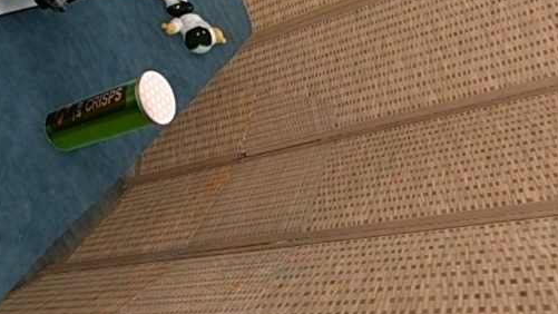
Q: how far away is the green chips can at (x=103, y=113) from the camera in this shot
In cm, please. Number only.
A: 62
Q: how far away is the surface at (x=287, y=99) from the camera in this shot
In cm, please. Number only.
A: 157
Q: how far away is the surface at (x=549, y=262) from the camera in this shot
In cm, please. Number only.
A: 67
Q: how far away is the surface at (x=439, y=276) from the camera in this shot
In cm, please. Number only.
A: 71
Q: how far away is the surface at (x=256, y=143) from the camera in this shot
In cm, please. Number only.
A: 157
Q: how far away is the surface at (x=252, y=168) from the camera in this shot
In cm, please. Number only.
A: 147
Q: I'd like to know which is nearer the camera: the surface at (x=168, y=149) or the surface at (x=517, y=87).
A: surface at (x=517, y=87)
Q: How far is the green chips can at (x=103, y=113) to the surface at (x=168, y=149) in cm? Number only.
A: 115
